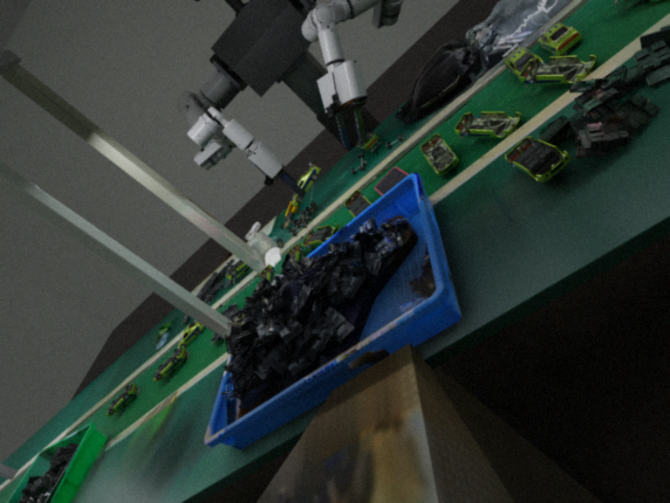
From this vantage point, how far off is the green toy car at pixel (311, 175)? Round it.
1.4m

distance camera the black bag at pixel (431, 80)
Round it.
1.3m

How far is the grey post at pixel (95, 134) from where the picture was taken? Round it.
1.2m

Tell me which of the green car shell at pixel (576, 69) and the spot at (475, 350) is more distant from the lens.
the spot at (475, 350)

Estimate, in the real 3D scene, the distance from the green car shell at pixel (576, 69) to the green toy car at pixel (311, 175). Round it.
0.7m

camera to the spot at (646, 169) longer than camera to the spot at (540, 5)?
no

